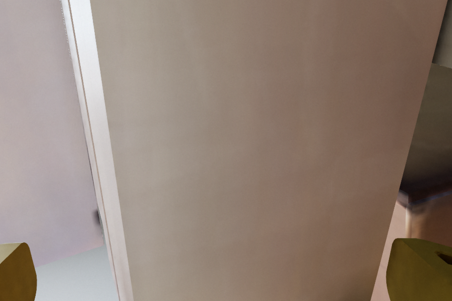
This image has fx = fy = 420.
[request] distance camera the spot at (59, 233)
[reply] 16.5 centimetres
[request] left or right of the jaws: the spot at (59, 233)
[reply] left
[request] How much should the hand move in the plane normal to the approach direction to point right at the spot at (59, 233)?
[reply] left by 5.8 centimetres; down by 4.8 centimetres
